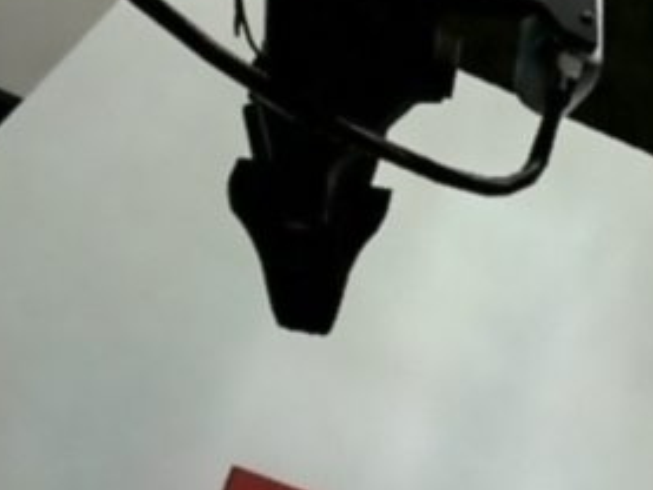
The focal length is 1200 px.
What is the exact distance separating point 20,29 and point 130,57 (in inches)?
20.16

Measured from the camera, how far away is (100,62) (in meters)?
0.810

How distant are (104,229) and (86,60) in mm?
170

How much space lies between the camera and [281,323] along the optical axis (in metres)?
0.459

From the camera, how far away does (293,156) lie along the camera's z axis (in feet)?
1.291

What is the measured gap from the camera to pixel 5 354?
0.595 metres

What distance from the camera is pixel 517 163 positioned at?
89.4 cm

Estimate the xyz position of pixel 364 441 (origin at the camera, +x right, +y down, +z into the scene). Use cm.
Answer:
(2.0, 10.3, 63.3)

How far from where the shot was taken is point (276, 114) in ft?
1.366

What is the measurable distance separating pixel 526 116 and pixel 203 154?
11.86 inches

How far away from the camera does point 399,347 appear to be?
27.46 inches

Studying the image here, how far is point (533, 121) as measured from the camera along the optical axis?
3.119ft

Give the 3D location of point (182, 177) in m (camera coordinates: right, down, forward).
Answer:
(-0.090, -0.042, 0.747)

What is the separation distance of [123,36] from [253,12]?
126 mm

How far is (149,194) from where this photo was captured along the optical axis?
2.375 ft

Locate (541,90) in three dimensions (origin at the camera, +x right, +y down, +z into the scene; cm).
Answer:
(7.1, -5.1, 40.1)

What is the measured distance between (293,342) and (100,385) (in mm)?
119
